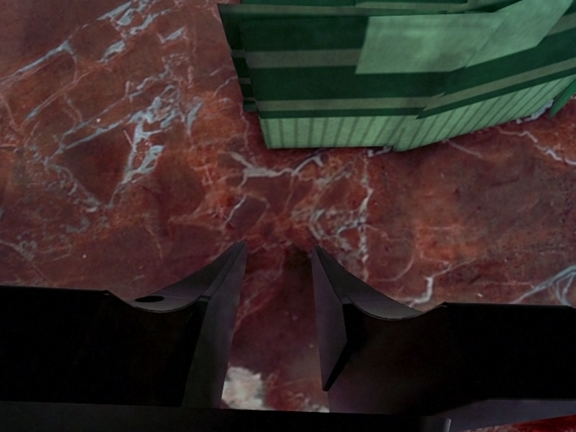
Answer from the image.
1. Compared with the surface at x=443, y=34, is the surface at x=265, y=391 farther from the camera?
yes
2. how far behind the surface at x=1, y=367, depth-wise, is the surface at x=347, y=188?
approximately 5.3 in
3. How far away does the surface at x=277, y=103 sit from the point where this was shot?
approximately 4.7 in
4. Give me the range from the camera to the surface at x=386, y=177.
approximately 6.5 in
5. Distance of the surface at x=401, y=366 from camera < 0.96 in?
no
